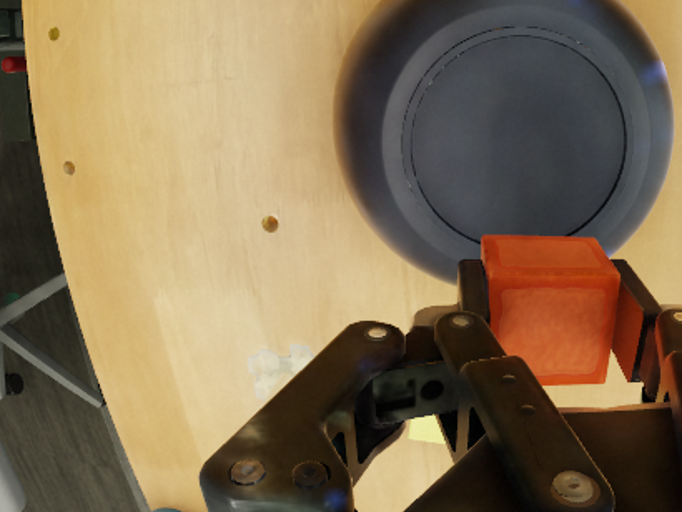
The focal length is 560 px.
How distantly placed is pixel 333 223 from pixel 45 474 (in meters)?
1.778

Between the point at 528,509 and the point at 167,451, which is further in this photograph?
the point at 167,451

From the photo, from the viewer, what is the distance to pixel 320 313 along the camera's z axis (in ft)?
1.047

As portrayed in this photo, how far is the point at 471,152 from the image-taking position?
207 millimetres

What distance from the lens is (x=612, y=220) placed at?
0.678 ft

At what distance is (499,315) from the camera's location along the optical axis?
0.484 ft

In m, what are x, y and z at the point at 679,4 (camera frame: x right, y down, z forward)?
(0.164, -0.126, 0.222)

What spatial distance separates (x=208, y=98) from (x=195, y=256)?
91 millimetres

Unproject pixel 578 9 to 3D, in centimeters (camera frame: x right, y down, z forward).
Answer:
(8.6, -9.3, 18.2)

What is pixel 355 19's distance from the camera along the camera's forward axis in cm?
25.6

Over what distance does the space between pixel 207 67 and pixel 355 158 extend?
0.109 metres

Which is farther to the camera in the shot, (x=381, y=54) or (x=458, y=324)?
(x=381, y=54)

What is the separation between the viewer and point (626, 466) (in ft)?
0.251

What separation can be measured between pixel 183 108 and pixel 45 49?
102 mm

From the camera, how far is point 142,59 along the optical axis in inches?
11.04

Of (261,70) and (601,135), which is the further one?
(261,70)

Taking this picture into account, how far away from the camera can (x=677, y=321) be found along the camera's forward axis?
111 millimetres
